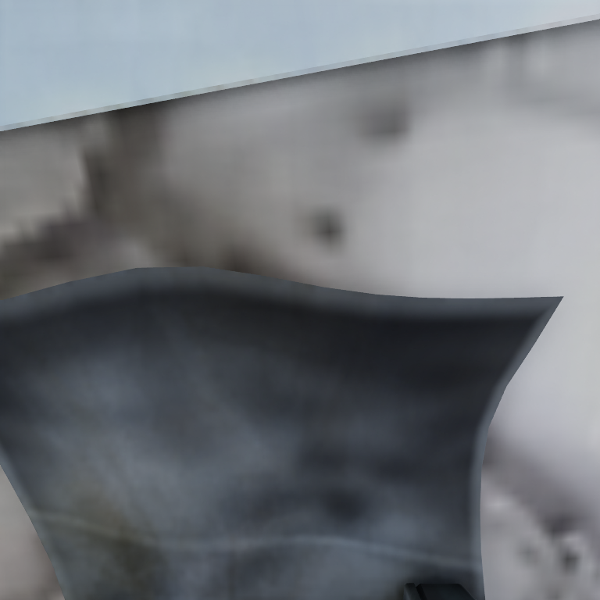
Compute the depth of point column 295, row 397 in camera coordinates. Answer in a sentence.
Point column 295, row 397 sits about 2.5 in away.
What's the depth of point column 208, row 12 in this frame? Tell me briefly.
Roughly 2.8 in from the viewpoint.
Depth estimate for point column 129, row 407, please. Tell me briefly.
Close to 2.5 in.
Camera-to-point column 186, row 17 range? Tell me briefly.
Around 2.8 in.
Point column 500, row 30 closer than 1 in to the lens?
no
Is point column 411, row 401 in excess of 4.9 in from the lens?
no
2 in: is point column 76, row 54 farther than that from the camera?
yes
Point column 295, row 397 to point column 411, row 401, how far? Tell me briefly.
About 0.5 in.
